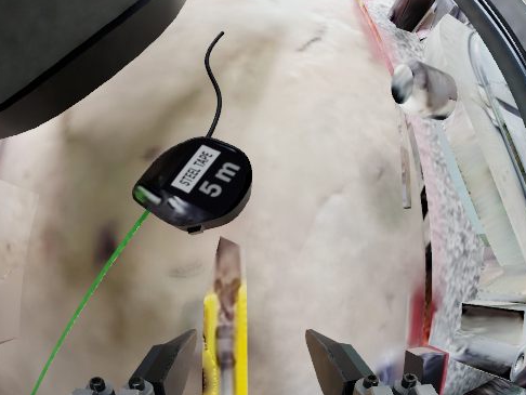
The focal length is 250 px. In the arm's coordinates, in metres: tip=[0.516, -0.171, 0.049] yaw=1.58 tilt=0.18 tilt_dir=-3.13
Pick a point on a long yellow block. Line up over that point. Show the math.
Long yellow block: at (228, 320)
Spot straight below the gripper: (250, 313)
Offset right in the picture ≈ -0.016 m
Offset up in the picture ≈ -0.003 m
Picture right, in the arm's axes = (cos(yaw), sin(yaw)) = (cos(1.58), sin(1.58)) = (-0.009, 1.000)
Picture up, in the arm's axes = (-sin(yaw), cos(yaw)) = (-1.000, -0.009)
Move = offset right · picture right + offset up · picture up = -0.016 · (-0.009, 1.000) + (-0.003) · (-1.000, -0.009) = (0.003, -0.016) m
Goal = tip + move = (0.516, -0.171) + (0.003, -0.016) = (0.519, -0.187) m
Distance to move = √(0.003² + (-0.016)²) = 0.016 m
Lined up before moving (within 0.02 m)? 0.016 < 0.02, so yes
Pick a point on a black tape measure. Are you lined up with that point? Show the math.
Black tape measure: at (183, 174)
Spot straight below the gripper: (250, 313)
Offset right in the picture ≈ -0.046 m
Offset up in the picture ≈ 0.098 m
Picture right, in the arm's axes = (cos(yaw), sin(yaw)) = (cos(1.58), sin(1.58)) = (-0.009, 1.000)
Picture up, in the arm's axes = (-sin(yaw), cos(yaw)) = (-1.000, -0.009)
Move = offset right · picture right + offset up · picture up = -0.046 · (-0.009, 1.000) + 0.098 · (-1.000, -0.009) = (-0.098, -0.047) m
Goal = tip + move = (0.516, -0.171) + (-0.098, -0.047) = (0.418, -0.218) m
Distance to move = √((-0.098)² + (-0.047)²) = 0.109 m
Lined up (within 0.02 m)? 0.109 ≥ 0.02, so no
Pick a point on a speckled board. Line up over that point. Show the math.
Speckled board: at (462, 255)
Spot straight below the gripper: (250, 313)
Offset right in the picture ≈ 0.209 m
Offset up in the picture ≈ 0.039 m
Picture right, in the arm's axes = (cos(yaw), sin(yaw)) = (cos(1.58), sin(1.58)) = (-0.009, 1.000)
Picture up, in the arm's axes = (-sin(yaw), cos(yaw)) = (-1.000, -0.009)
Move = offset right · picture right + offset up · picture up = 0.209 · (-0.009, 1.000) + 0.039 · (-1.000, -0.009) = (-0.041, 0.209) m
Goal = tip + move = (0.516, -0.171) + (-0.041, 0.209) = (0.475, 0.038) m
Distance to move = √((-0.041)² + 0.209²) = 0.213 m
Lined up before moving (within 0.02 m)? 0.213 ≥ 0.02, so no
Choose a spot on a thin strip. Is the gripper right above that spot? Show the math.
Thin strip: at (404, 147)
Spot straight below the gripper: (250, 313)
Offset right in the picture ≈ 0.146 m
Offset up in the picture ≈ 0.144 m
Picture right, in the arm's axes = (cos(yaw), sin(yaw)) = (cos(1.58), sin(1.58)) = (-0.009, 1.000)
Picture up, in the arm's axes = (-sin(yaw), cos(yaw)) = (-1.000, -0.009)
Move = offset right · picture right + offset up · picture up = 0.146 · (-0.009, 1.000) + 0.144 · (-1.000, -0.009) = (-0.145, 0.145) m
Goal = tip + move = (0.516, -0.171) + (-0.145, 0.145) = (0.371, -0.026) m
Distance to move = √((-0.145)² + 0.145²) = 0.205 m
Lined up (within 0.02 m)? 0.205 ≥ 0.02, so no
